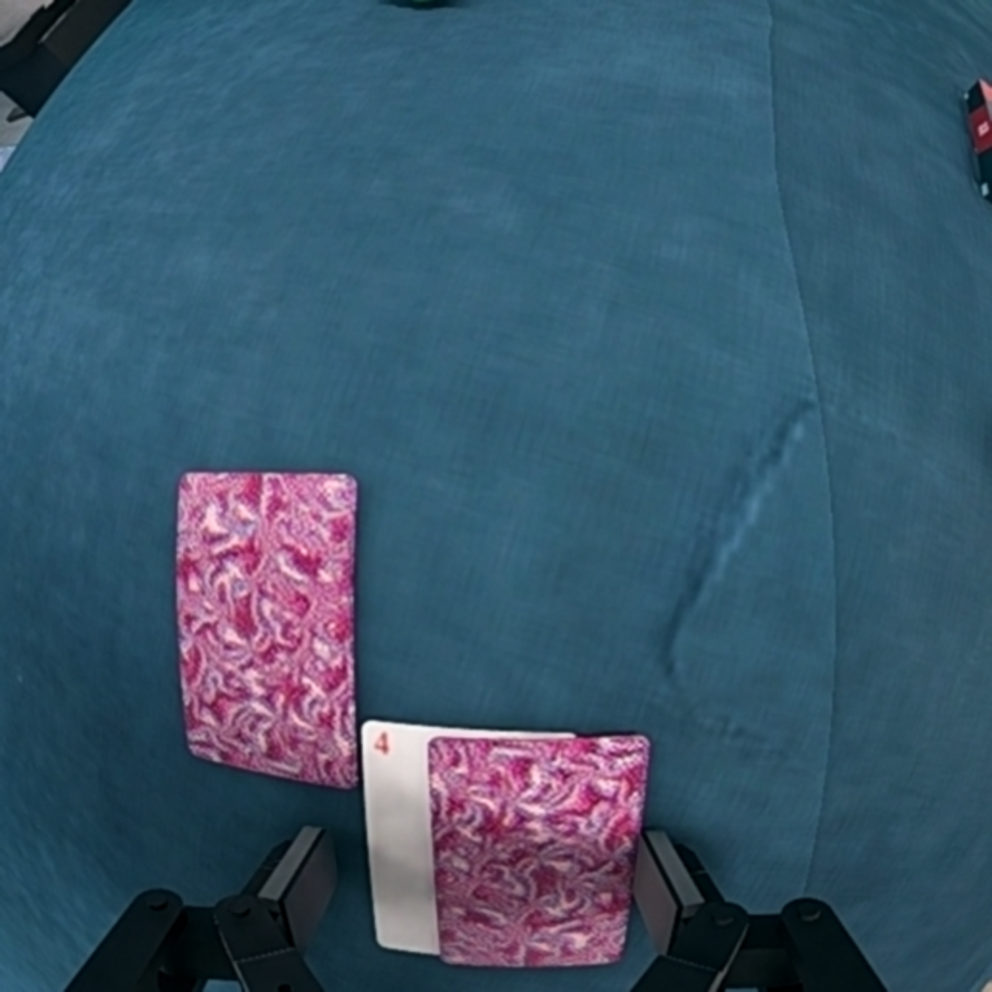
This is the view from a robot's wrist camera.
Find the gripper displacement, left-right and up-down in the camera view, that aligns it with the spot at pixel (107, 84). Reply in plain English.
The horizontal and vertical correction to target the spot at pixel (107, 84) is 207 millimetres to the left and 327 millimetres up.
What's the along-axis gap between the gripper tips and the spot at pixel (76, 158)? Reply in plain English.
Depth-wise, along the approach, the spot at pixel (76, 158) lies in front of the fingers by 6 millimetres.
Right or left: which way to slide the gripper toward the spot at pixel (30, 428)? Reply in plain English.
With the gripper as reference, the spot at pixel (30, 428) sits to the left.
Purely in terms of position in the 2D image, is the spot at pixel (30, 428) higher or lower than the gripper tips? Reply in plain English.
The spot at pixel (30, 428) is higher in the 2D image.
